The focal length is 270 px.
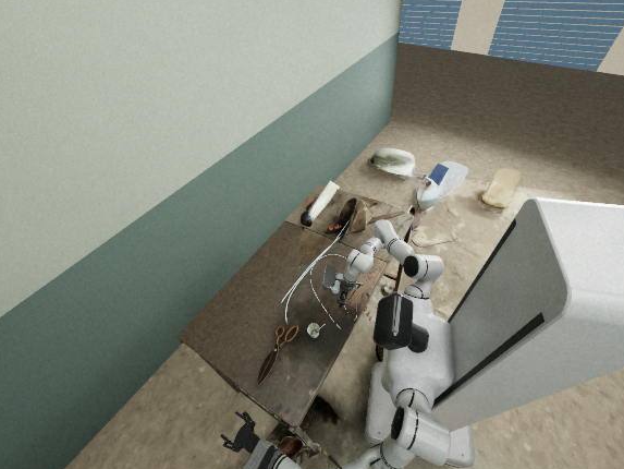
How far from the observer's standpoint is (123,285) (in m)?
1.503

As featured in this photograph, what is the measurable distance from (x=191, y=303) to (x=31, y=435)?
2.987ft

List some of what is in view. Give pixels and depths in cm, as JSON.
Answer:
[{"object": "large scissors", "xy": [266, 368], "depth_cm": 110.3}, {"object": "brown cloth", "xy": [357, 224], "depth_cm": 146.5}]

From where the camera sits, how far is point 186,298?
6.266 feet

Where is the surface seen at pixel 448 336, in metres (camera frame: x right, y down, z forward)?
(0.410, 0.304, 0.781)

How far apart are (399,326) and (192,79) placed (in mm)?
1492

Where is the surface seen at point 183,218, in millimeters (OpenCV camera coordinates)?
(-749, -90, 1662)

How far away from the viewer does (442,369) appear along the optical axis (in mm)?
721

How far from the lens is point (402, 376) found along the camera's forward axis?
28.51 inches

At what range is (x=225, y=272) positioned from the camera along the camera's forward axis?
2152 millimetres

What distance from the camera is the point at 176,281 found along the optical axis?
1.790m

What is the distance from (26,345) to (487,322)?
69.27 inches

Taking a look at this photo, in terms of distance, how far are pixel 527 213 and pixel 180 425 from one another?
2089mm

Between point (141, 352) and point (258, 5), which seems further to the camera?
point (141, 352)

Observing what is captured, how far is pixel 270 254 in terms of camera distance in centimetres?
150.4

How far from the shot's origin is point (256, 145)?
1.941 m

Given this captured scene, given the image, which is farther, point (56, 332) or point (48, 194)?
point (56, 332)

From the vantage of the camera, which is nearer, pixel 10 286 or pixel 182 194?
pixel 10 286
